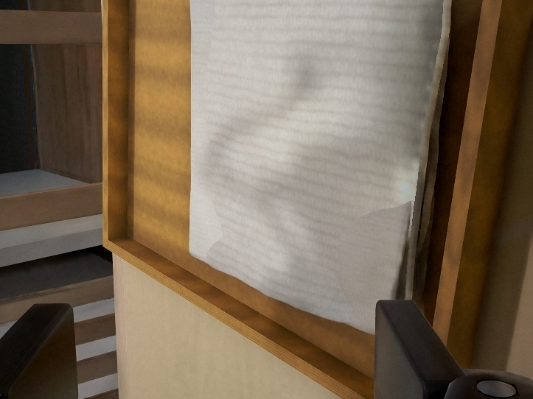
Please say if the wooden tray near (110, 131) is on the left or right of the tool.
left
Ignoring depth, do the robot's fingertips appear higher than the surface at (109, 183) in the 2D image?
no
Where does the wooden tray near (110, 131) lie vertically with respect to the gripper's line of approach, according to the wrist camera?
up by 1.3 cm
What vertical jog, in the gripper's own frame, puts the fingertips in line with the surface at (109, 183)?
down by 2.6 cm
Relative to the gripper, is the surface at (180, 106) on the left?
yes
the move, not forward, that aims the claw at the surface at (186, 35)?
left by 3.6 cm and up by 7.8 cm
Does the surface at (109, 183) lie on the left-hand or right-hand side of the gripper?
left
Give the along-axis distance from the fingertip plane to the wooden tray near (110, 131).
36.3 cm
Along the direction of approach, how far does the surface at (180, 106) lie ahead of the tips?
32.1 cm
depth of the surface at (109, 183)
50.2 cm
